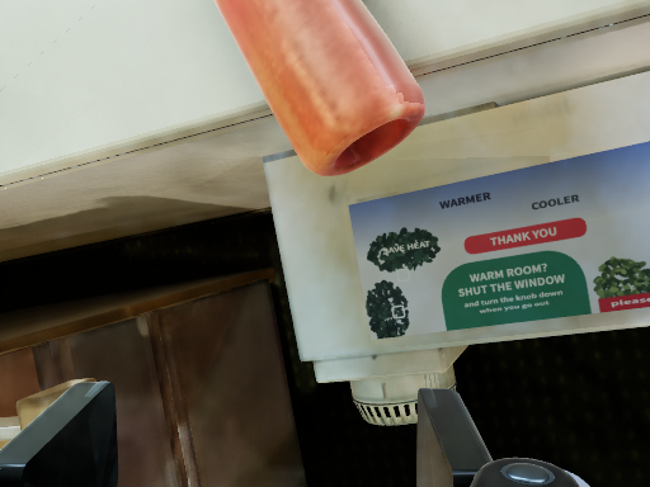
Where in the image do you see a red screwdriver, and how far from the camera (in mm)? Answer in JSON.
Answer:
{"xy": [363, 83], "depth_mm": 143}

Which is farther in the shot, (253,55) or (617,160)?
(617,160)

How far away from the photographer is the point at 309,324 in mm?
378

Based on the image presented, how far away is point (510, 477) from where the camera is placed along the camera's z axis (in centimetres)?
7.5

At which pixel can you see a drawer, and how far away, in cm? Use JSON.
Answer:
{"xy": [240, 406], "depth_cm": 85.7}

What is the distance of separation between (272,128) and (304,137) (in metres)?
0.147

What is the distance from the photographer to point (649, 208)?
1.002 feet

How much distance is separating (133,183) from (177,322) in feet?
1.283

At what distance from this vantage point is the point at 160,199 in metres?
0.531

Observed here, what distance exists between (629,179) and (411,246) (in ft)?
0.361

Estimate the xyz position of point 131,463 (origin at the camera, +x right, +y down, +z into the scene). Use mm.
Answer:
(-194, 221, 656)

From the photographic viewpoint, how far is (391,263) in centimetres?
35.5

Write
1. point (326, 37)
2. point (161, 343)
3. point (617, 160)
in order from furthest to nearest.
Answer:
point (161, 343) > point (617, 160) > point (326, 37)

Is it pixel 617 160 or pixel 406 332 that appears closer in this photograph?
pixel 617 160

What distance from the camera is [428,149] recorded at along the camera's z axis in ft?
1.125

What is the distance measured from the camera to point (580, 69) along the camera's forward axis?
0.928ft

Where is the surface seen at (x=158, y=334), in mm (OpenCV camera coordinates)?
(-185, 101, 726)

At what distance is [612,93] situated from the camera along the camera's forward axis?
0.308 metres

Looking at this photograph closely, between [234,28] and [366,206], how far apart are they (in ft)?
0.674
